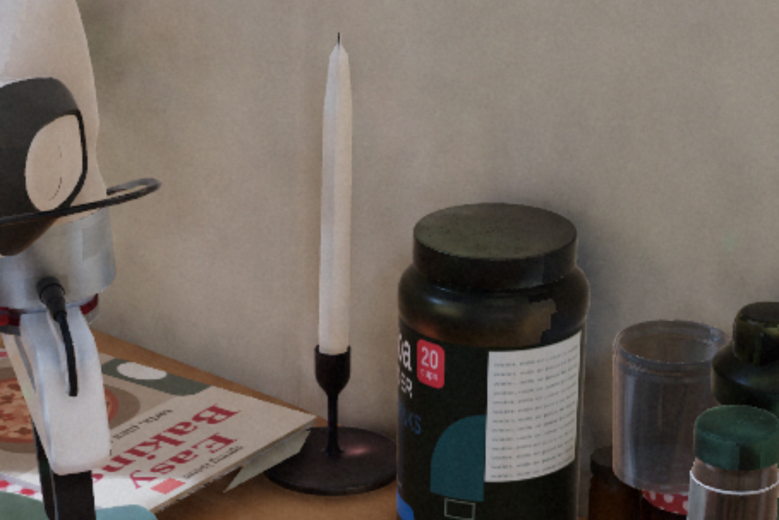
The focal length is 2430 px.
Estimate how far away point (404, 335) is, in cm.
166.5
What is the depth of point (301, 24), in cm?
181.3
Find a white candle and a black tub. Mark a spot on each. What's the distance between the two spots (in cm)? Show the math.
White candle: pixel (337, 320), depth ≈ 179.6 cm
Black tub: pixel (510, 400), depth ≈ 163.7 cm
Gap across the image ≈ 12.9 cm
Depth gap = 179.6 - 163.7 = 15.9 cm
Distance = sqrt(gap across the image^2 + depth gap^2) = sqrt(12.9^2 + 15.9^2) = 20.5 cm
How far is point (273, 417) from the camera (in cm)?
187.7
